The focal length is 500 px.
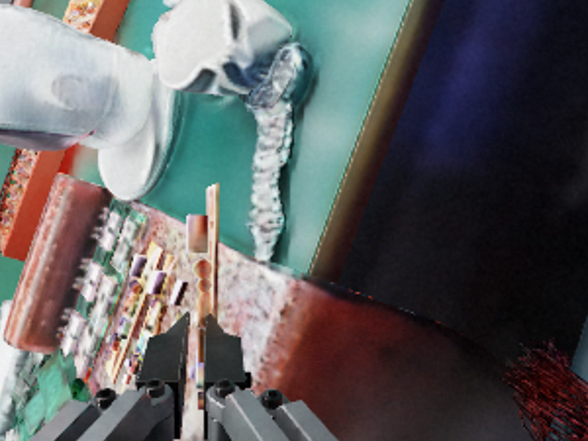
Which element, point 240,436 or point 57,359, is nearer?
point 240,436

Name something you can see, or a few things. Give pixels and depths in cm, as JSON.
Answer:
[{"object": "white rounded block", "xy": [208, 44], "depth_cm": 27.5}, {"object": "circuit board", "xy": [206, 293], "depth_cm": 19.8}]

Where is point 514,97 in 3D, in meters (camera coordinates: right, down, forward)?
(0.422, -0.241, 1.060)

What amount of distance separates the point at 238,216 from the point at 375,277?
0.891 metres

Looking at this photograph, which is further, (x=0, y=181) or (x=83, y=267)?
(x=0, y=181)

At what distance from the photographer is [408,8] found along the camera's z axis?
261mm

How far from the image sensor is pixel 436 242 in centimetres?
109.0

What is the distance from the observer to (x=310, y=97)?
29.2cm

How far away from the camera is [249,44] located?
285mm

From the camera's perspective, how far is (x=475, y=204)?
3.463 ft

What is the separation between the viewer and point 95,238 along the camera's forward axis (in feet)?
1.376

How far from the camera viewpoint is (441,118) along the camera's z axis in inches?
45.56

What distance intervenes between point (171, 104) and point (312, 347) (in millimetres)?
224

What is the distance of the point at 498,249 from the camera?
39.46 inches

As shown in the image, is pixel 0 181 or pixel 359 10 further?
pixel 0 181

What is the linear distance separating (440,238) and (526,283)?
18.5cm

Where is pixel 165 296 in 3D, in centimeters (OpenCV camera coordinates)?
(-8.7, 5.2, 32.9)

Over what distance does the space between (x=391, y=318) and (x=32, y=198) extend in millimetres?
422
